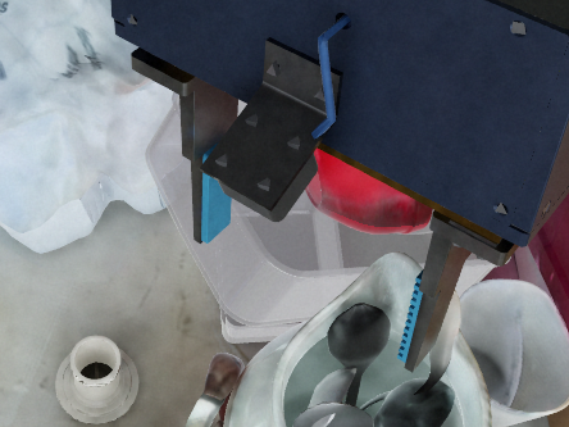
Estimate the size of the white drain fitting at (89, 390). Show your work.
Actual size ~ 5.0 cm
Opposite edges: (69, 415), (123, 351)
Size in the image = sqrt((123 - 69)**2 + (415 - 351)**2) = 84 px
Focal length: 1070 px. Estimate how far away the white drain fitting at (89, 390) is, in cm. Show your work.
Distance from the camera = focal length * actual size / size in the image = 1070 * 5.0 / 84 = 63.7 cm
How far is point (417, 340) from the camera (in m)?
0.383
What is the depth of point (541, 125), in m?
0.279
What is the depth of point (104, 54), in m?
0.679
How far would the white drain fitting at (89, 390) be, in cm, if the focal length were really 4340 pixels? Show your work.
Distance from the camera = focal length * actual size / size in the image = 4340 * 5.0 / 84 = 258.3 cm
